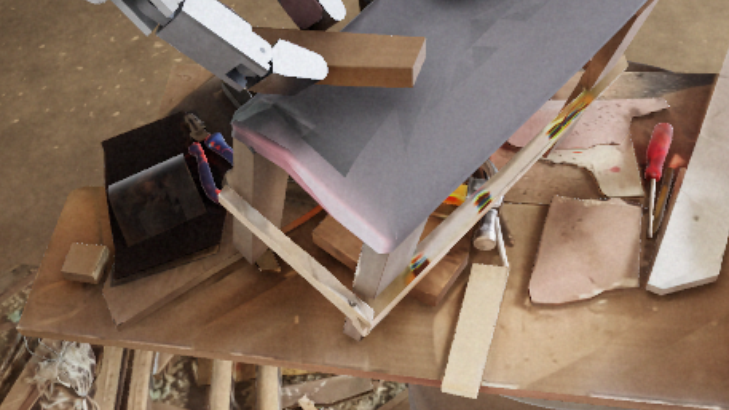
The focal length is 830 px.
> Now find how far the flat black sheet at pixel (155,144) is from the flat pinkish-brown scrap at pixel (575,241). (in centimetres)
~52.8 cm
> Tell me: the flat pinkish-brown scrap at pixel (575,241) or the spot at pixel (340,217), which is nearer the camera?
the spot at pixel (340,217)
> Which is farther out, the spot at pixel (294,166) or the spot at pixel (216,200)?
the spot at pixel (216,200)
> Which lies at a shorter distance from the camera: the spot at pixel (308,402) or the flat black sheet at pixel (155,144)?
the flat black sheet at pixel (155,144)
